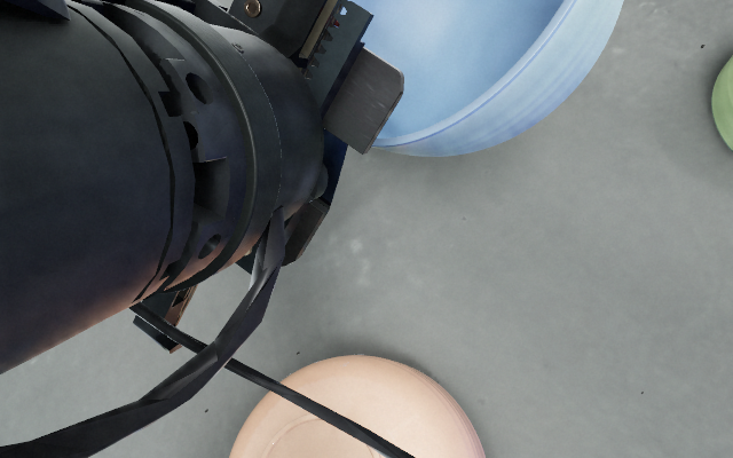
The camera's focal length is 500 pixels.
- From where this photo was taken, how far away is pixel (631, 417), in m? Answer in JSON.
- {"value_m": 0.268}
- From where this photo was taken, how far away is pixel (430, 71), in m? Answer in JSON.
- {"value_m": 0.271}
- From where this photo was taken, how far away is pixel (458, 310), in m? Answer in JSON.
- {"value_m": 0.318}
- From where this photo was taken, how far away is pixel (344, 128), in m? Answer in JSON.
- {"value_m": 0.158}
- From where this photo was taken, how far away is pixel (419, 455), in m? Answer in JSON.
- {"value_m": 0.228}
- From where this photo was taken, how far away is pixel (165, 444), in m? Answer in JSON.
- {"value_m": 0.328}
